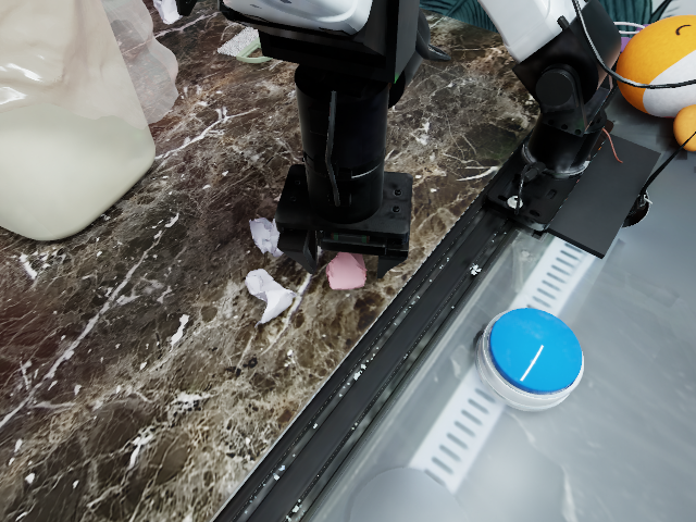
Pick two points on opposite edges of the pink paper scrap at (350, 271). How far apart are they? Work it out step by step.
Actual size: about 3.9 cm
Edge pixels: (326, 271), (366, 271)
Size in the image = 366 - 326 = 40 px
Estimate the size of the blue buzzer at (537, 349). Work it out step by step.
Actual size: about 8.1 cm
Edge pixels: (493, 394), (564, 323)
Size in the image = sqrt((564 - 493)^2 + (394 - 323)^2) = 100 px
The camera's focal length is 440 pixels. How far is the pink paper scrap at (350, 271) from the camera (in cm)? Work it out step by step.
Distance = focal length * actual size / size in the image = 440 * 3.9 / 40 = 42.9 cm
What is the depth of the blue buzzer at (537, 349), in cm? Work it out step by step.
Distance = focal length * actual size / size in the image = 440 * 8.1 / 100 = 35.6 cm
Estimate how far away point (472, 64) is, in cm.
63.5
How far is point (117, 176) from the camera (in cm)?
46.7
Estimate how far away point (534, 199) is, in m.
0.457
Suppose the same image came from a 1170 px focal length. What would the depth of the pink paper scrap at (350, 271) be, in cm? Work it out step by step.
Distance = focal length * actual size / size in the image = 1170 * 3.9 / 40 = 114.1 cm
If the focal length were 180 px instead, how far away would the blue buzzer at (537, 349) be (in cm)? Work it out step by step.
Distance = focal length * actual size / size in the image = 180 * 8.1 / 100 = 14.6 cm
